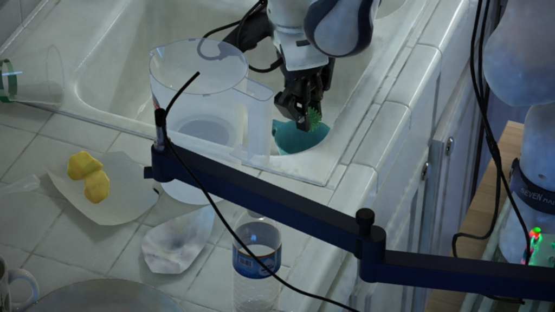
What is the Euclidean distance between point (x=415, y=170) and the green spiky ball at pixel (x=313, y=124) (m)? Round it. Digits only. 0.2
How far is point (x=376, y=153) beyond point (x=215, y=207) as seen from the camera (m)? Round it. Digits only. 0.8
The green spiky ball at pixel (x=313, y=124) — depth (m)? Round it. Digits only. 2.5
Tell me the distance between the camera and point (x=213, y=262). Report lengths in m. Round it. Digits only. 2.2
camera to point (x=415, y=170) distance pls
Report lengths in m. Round it. Digits only. 2.6
Please tell me the depth of point (x=8, y=149) as seen from the camera. Report lengths in m. Round it. Digits only. 2.3
